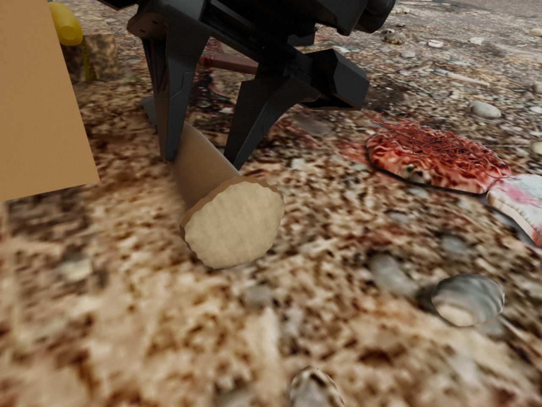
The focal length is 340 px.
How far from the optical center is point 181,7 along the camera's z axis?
0.163 metres

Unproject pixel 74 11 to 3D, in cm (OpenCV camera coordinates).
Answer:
(-24.7, -24.1, 42.4)

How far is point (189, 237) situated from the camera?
0.149 m

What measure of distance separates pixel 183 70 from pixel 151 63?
1.39 inches

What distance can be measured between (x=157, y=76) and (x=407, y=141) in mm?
197

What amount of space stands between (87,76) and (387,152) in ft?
1.043

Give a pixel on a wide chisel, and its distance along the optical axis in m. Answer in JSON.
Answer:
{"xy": [207, 190], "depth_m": 0.159}

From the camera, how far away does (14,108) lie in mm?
117

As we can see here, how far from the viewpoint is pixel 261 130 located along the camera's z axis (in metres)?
0.214

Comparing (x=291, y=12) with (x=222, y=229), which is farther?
(x=291, y=12)

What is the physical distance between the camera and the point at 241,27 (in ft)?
0.628

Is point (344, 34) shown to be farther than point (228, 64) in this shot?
No

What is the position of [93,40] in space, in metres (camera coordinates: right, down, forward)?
(-0.182, -0.167, 0.346)

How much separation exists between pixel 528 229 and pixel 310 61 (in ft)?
0.580

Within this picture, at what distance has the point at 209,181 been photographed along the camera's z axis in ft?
0.535

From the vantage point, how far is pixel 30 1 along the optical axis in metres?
0.104

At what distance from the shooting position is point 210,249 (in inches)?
6.12

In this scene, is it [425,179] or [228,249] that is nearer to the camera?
[228,249]
